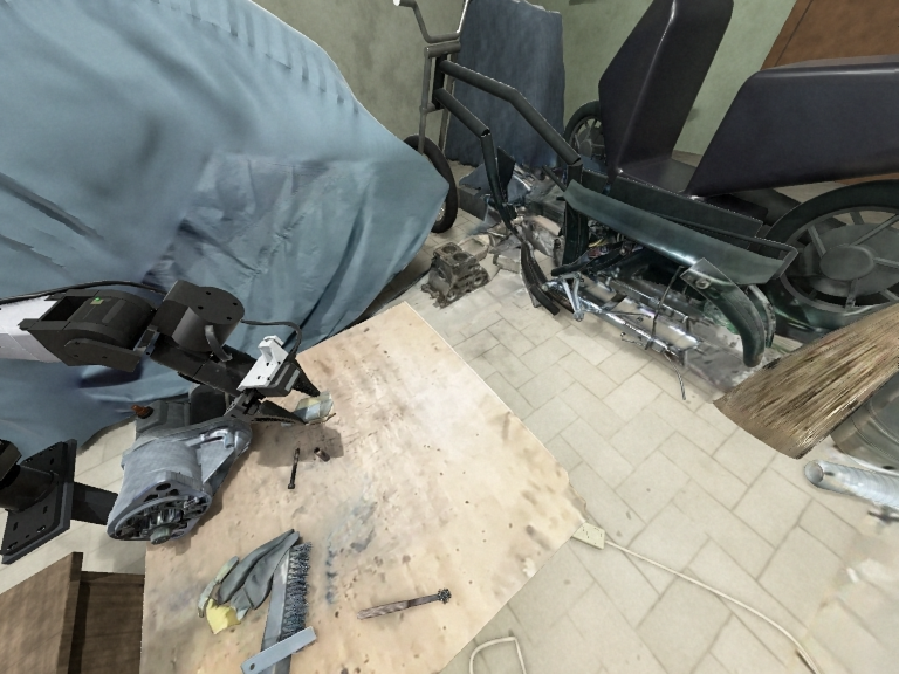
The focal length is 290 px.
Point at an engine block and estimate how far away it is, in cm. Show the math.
Position in the image: (451, 272)
Opposite edges: (436, 248), (462, 295)
Span in the image = √((462 - 436)² + (295 - 248)²) = 54 px
Real span ≈ 27.5 cm
Depth = focal length · real span / span in the image = 290 · 27.5 / 54 = 147.7 cm
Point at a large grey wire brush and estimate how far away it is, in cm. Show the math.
Position in the image: (286, 595)
Opposite edges: (270, 594), (306, 600)
Span in the image = √((306 - 270)² + (600 - 594)²) = 36 px
Real span ≈ 4.9 cm
Depth = focal length · real span / span in the image = 290 · 4.9 / 36 = 39.5 cm
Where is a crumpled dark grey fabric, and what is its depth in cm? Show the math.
Position in the image: (259, 582)
Opposite edges: (244, 557), (272, 579)
Span in the image = √((272 - 244)² + (579 - 557)²) = 36 px
Real span ≈ 5.3 cm
Depth = focal length · real span / span in the image = 290 · 5.3 / 36 = 42.7 cm
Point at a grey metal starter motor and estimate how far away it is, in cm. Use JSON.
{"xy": [166, 451], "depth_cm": 46.4}
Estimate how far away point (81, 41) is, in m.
0.65
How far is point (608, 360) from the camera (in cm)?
121.2
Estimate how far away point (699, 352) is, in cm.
120.4
